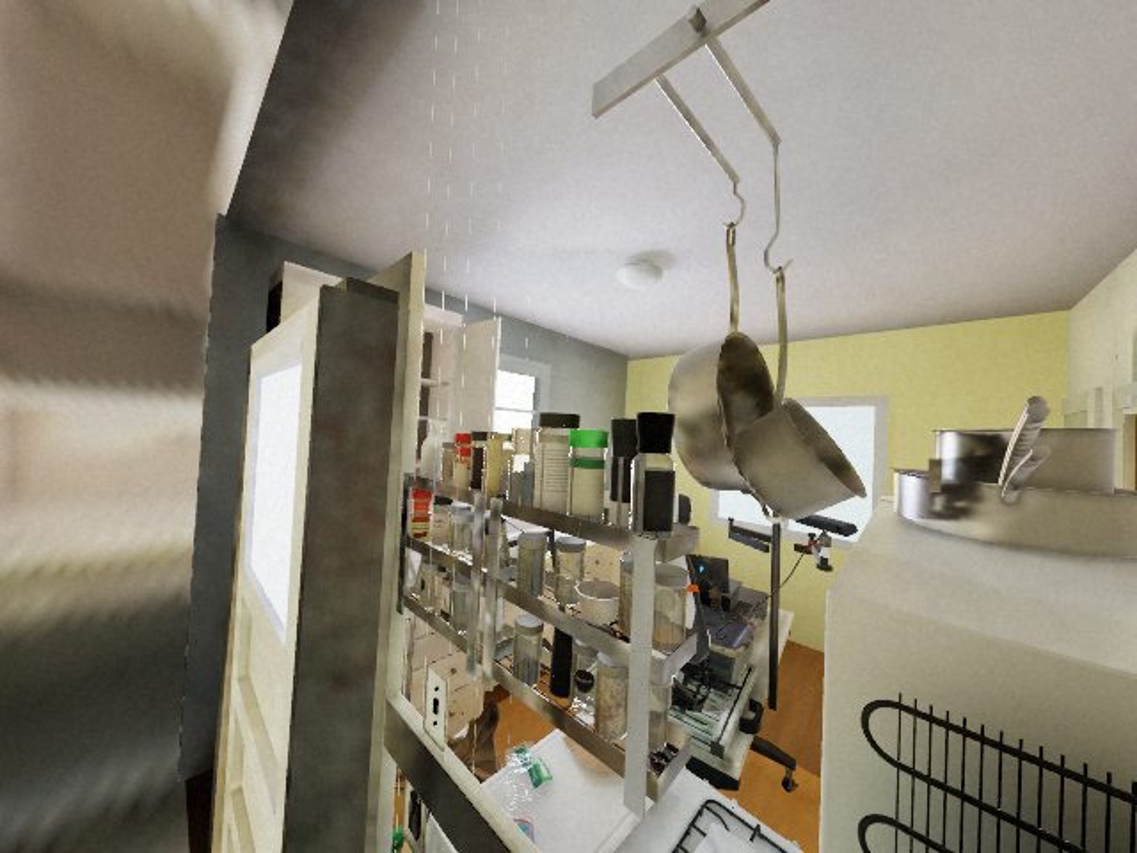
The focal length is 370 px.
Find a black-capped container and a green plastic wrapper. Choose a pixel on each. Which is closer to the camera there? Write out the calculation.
Black-capped container: pixel (644, 477), depth ≈ 41.1 cm
Green plastic wrapper: pixel (526, 763), depth ≈ 90.3 cm
Depths: 41.1 < 90.3
Answer: black-capped container
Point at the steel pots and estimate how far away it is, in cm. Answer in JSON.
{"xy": [985, 512], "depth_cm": 50.5}
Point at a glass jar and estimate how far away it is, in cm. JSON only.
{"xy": [530, 654], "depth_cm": 53.8}
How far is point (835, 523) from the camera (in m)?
0.997
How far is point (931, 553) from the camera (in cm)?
45.5
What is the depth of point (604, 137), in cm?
119.6
